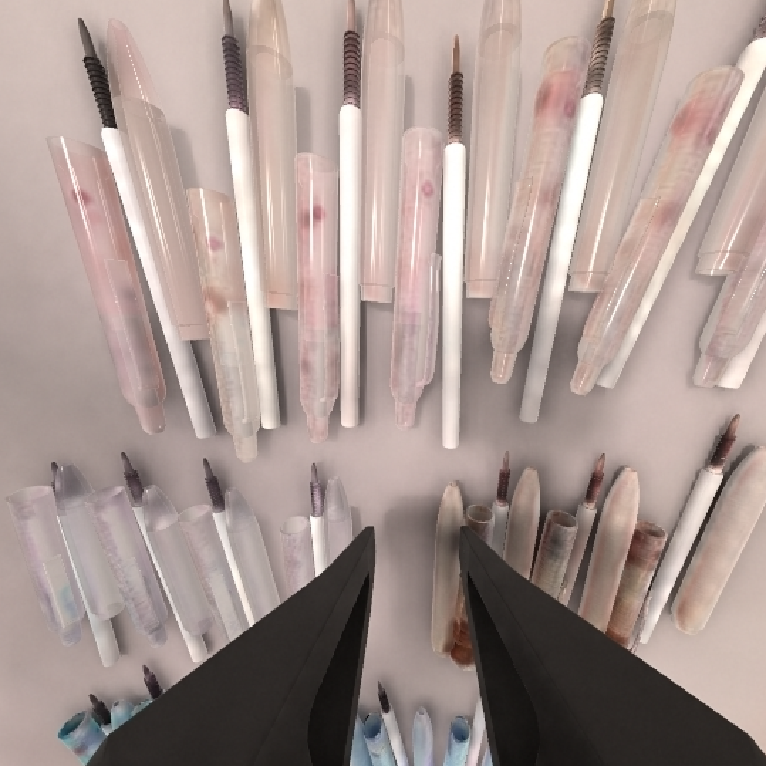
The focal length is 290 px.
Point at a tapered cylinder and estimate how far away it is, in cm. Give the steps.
Location: (276, 95)
Endpoints: (250, 137), (296, 135)
Size in the image = sqrt((296 - 250)^2 + (137 - 135)^2) = 46 px
Actual size ≈ 1.1 cm
Depth = focal length * actual size / size in the image = 290 * 1.1 / 46 = 6.9 cm
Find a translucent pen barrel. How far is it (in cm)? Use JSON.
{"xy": [161, 213], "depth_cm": 7.7}
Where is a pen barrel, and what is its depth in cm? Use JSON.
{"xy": [441, 613], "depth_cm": 12.1}
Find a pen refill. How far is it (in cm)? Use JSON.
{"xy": [562, 265], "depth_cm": 8.4}
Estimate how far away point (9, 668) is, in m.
0.151
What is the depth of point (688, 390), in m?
0.102
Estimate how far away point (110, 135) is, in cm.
7.6
